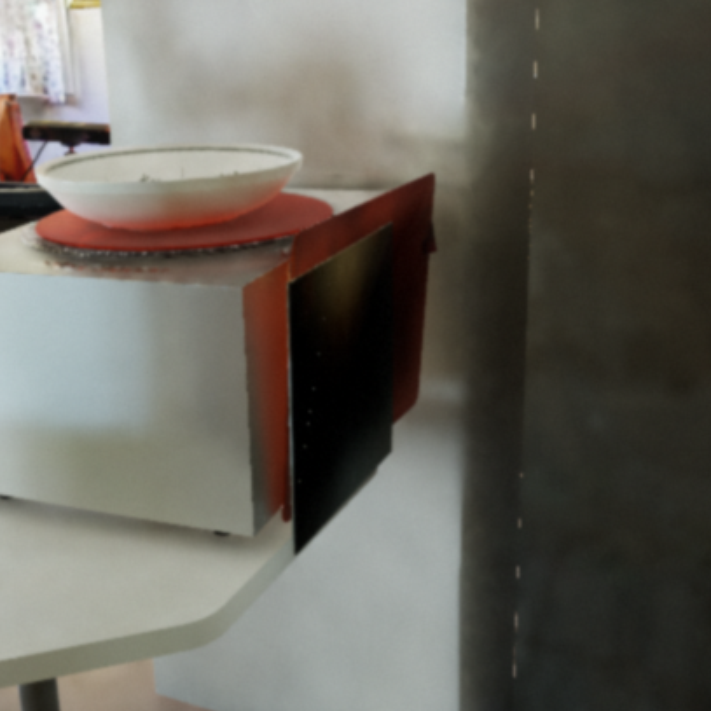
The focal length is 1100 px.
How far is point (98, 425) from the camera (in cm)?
121.8
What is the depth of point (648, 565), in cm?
156.4
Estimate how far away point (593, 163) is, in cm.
144.1
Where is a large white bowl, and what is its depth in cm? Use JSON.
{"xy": [137, 201], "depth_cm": 123.6}
